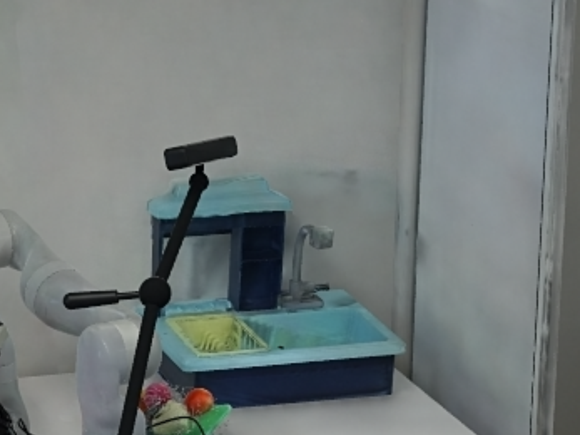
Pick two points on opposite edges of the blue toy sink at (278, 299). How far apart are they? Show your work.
Real size ≈ 37.2 cm
Edges: (274, 190), (283, 402)
Apparent size = √((283 − 274)² + (402 − 190)²) = 212 px
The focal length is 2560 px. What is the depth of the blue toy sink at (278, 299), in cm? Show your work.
Depth = focal length × real size ÷ apparent size = 2560 × 37.2 ÷ 212 = 449.2 cm
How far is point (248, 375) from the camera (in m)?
4.324
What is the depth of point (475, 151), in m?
4.379
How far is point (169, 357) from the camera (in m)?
4.314
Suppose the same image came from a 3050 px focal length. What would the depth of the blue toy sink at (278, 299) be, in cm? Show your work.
Depth = focal length × real size ÷ apparent size = 3050 × 37.2 ÷ 212 = 535.2 cm
